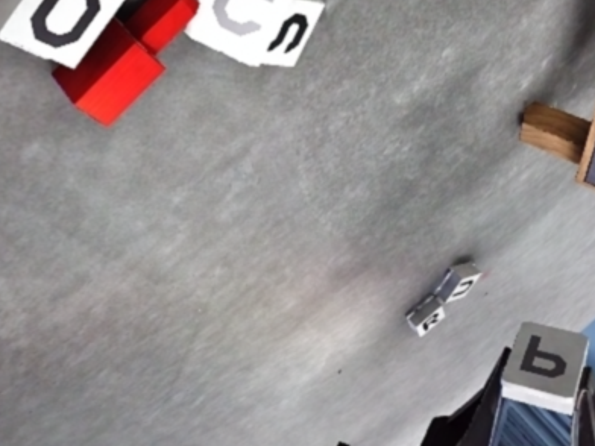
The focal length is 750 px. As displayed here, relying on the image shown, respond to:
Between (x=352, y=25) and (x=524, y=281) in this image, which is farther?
(x=524, y=281)

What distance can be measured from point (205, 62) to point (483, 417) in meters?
0.148

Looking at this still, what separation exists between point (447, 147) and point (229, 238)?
123 millimetres

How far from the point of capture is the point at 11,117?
194 millimetres

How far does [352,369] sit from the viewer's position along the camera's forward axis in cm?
49.6

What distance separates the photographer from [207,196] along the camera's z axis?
0.881ft

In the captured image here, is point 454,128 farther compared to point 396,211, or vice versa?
point 396,211

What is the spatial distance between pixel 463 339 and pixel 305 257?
1.012 feet

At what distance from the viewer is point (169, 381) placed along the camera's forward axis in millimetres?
349

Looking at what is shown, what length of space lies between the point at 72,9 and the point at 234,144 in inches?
3.76

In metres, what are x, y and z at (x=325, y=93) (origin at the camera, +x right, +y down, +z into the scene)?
(0.010, -0.047, 0.269)

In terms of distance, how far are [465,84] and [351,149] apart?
6.3cm

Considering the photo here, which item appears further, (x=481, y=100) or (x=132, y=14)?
(x=481, y=100)

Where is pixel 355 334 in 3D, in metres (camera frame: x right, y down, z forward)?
(0.035, 0.067, 0.455)

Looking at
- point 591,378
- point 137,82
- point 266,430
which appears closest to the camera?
point 137,82

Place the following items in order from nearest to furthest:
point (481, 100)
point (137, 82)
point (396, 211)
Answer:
1. point (137, 82)
2. point (481, 100)
3. point (396, 211)

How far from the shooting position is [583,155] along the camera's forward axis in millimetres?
352

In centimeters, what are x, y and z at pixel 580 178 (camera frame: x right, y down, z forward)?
(14.0, -2.2, 36.7)

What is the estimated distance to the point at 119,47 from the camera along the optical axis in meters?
0.184

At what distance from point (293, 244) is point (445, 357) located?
1.074 ft

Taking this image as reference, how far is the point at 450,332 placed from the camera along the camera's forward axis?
57.7 centimetres

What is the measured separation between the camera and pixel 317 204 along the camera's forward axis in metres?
0.320

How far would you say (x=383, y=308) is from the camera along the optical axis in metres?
0.453
